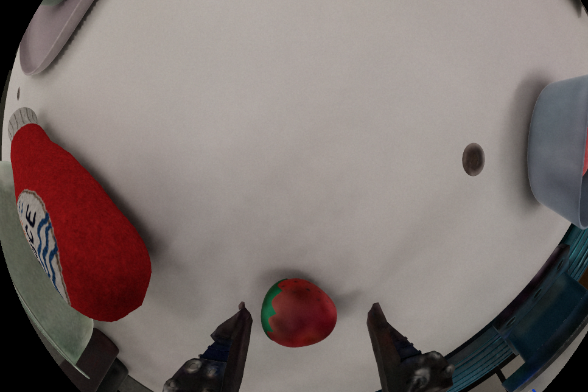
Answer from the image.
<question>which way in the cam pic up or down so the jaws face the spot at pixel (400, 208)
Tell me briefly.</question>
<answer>Go up to aim at the spot at pixel (400, 208).</answer>
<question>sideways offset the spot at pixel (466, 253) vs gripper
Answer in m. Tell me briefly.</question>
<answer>It comes to 0.113 meters to the right.</answer>
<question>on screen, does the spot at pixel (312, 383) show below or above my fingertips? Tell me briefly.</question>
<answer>In the shot, the spot at pixel (312, 383) is below the fingertips.</answer>
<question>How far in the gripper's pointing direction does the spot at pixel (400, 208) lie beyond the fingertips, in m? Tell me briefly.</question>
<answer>It's 0.010 meters.</answer>
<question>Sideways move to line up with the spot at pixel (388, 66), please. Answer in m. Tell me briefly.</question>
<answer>0.040 meters to the right or so.</answer>
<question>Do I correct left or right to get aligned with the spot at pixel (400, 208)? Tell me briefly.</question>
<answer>Right, judging by the image.</answer>
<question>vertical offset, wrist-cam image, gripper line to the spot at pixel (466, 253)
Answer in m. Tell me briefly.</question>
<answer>Jog 0.022 meters up.</answer>
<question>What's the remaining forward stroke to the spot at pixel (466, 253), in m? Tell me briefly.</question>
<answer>About 0.010 meters along the axis.</answer>
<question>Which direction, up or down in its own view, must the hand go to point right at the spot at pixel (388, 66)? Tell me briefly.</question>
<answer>Should be up.</answer>
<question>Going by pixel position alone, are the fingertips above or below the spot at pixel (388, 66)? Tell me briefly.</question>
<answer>The fingertips appear below the spot at pixel (388, 66) in the 2D image.</answer>
